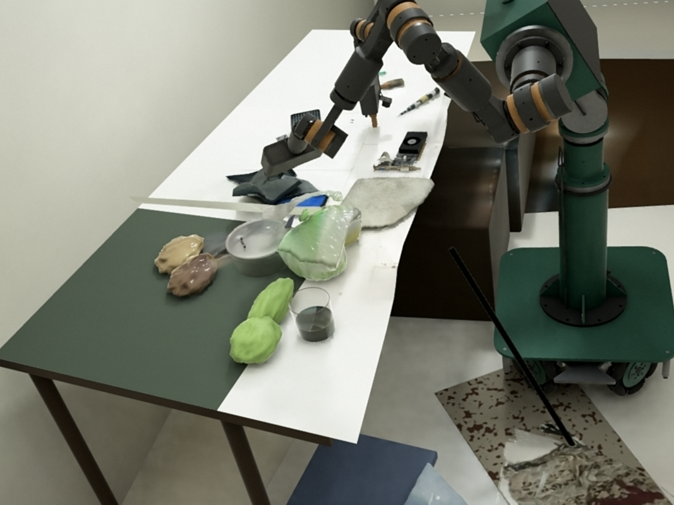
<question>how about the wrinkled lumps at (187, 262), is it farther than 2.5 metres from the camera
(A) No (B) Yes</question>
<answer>A</answer>
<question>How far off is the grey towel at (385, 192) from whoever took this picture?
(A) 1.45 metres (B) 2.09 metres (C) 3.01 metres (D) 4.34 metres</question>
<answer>B</answer>
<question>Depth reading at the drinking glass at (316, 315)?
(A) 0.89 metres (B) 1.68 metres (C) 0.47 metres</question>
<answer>B</answer>
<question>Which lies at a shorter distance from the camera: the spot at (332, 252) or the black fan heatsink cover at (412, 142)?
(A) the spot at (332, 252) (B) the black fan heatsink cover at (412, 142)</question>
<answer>A</answer>
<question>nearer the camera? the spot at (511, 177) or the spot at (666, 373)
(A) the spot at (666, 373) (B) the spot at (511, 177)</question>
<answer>A</answer>
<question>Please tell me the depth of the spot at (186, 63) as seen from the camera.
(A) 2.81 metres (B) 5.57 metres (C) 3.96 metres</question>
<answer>A</answer>
